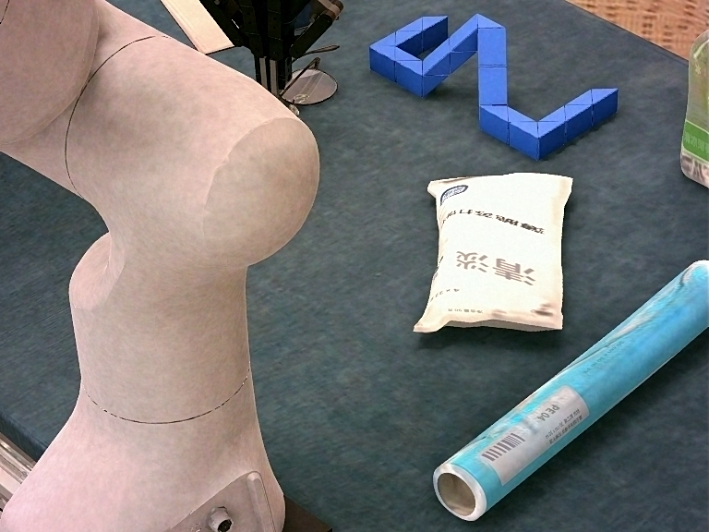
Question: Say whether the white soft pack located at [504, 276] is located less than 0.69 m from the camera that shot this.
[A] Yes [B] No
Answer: B

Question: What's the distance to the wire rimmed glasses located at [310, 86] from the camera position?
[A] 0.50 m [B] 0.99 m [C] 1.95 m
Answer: C

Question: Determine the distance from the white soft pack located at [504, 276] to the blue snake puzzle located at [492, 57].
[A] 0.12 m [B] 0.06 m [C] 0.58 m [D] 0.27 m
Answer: D

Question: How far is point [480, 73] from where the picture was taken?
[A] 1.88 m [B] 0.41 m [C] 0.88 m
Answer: A

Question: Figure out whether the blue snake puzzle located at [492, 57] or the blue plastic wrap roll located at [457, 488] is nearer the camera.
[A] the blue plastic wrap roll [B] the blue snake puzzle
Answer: A

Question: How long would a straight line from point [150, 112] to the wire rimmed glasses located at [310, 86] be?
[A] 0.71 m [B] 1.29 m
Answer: A

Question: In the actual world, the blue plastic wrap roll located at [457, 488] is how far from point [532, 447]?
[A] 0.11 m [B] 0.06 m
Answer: B

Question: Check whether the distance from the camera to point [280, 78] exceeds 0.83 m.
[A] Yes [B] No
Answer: A

